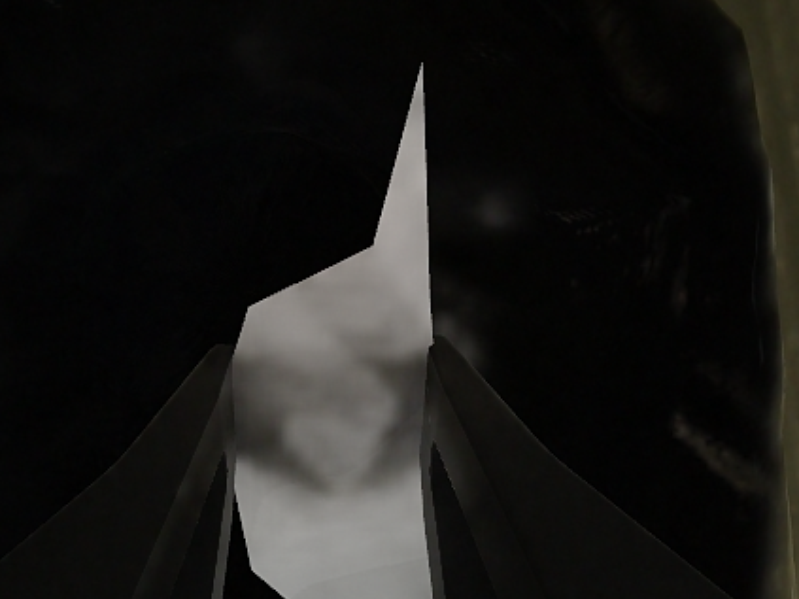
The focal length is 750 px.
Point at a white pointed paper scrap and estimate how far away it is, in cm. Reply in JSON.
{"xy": [371, 594], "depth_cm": 12.8}
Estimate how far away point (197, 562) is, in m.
0.095
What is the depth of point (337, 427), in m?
0.101
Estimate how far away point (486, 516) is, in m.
0.070
